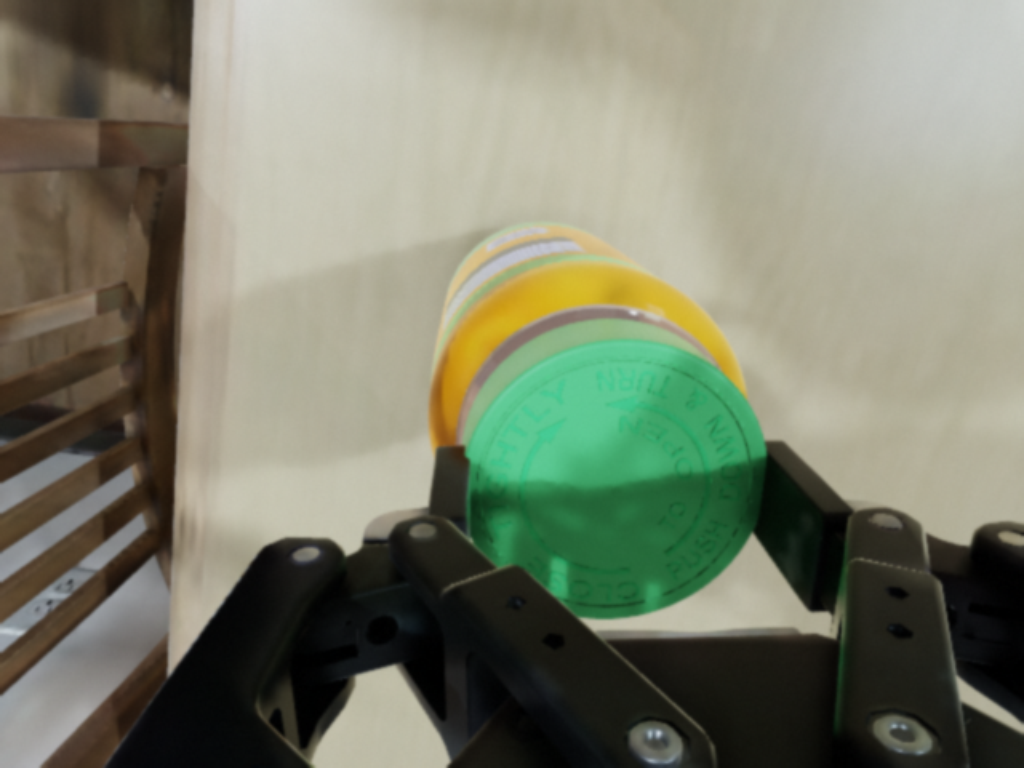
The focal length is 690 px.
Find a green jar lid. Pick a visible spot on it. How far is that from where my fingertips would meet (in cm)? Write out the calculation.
Where the fingertips would meet: at (603, 469), depth ≈ 17.1 cm
Green jar lid: at (634, 439), depth ≈ 15.2 cm
Forward = object depth - fingertip depth = 15.2 - 17.1 = -1.9 cm
Right of the fingertips ≈ 0.4 cm
Down from the fingertips ≈ -0.9 cm
Total distance = sqrt(forward^2 + right^2 + down^2) = sqrt((-1.9)^2 + 0.4^2 + (-0.9)^2) = 2.1 cm
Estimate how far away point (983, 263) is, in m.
0.342
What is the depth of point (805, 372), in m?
0.357
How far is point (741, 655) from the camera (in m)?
0.092
